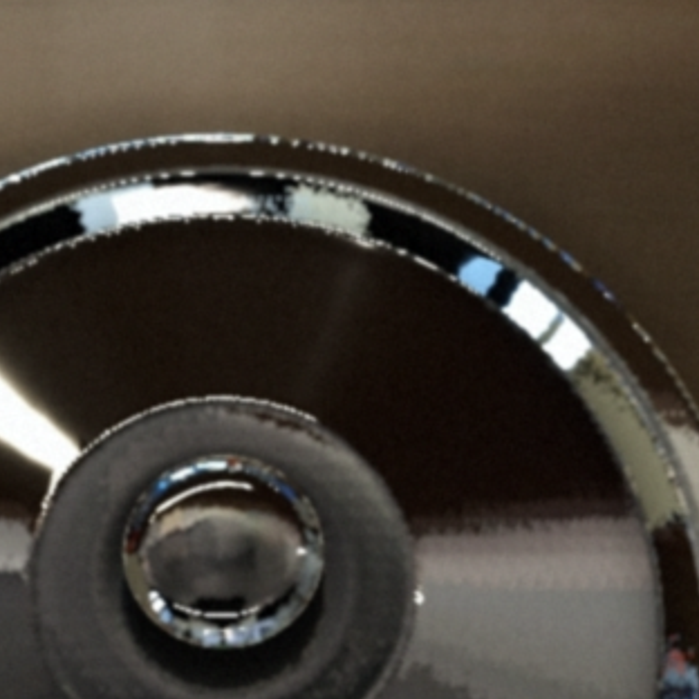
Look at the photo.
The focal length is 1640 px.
Relative to the camera, the spot at (516,473) sits at a depth of 15.9 centimeters.
Checking the spot at (653,5) against the spot at (664,491), the farther from the camera turns out to be the spot at (653,5).
Of the spot at (608,36) and the spot at (545,444), the one farther from the camera is the spot at (608,36).
The camera depth at the spot at (697,140) is 18.1 centimeters.
The spot at (679,276) sits 17.3 centimeters from the camera.
Measured in 3D, the distance from the spot at (664,491) to the spot at (545,444) is 1.2 centimeters.
From the spot at (679,276) to the spot at (608,36) it is 3.1 centimeters.
